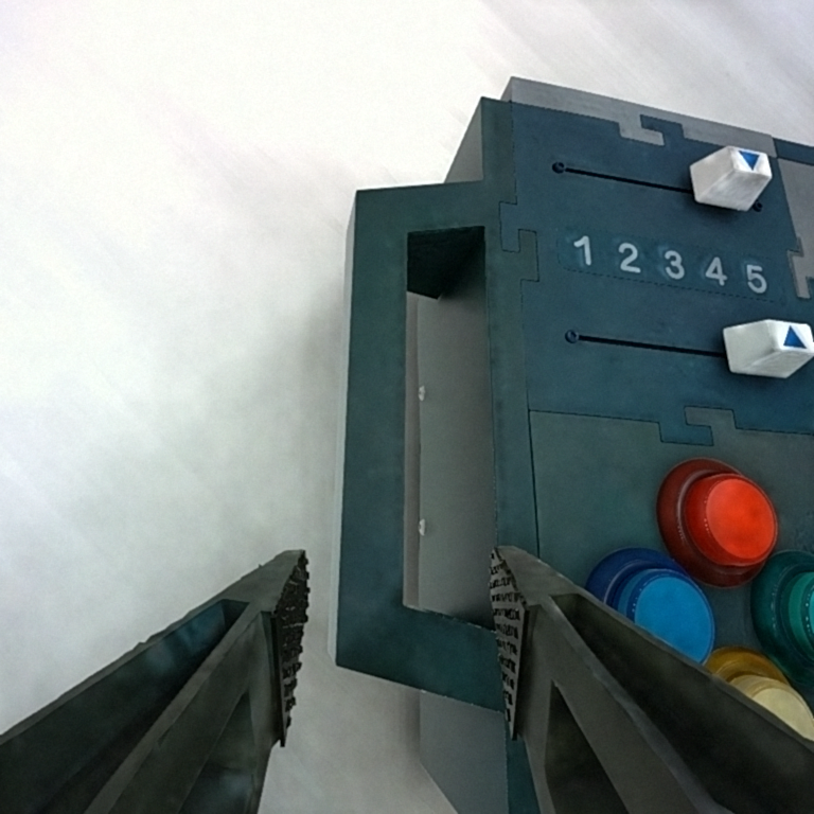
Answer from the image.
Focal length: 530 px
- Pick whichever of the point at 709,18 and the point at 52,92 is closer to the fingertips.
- The point at 52,92 is the closer one.
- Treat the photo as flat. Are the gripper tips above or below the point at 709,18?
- In the photo, the gripper tips are below the point at 709,18.
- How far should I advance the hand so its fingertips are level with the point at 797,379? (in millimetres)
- 71 mm along the approach axis.
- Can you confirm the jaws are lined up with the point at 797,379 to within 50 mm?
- no
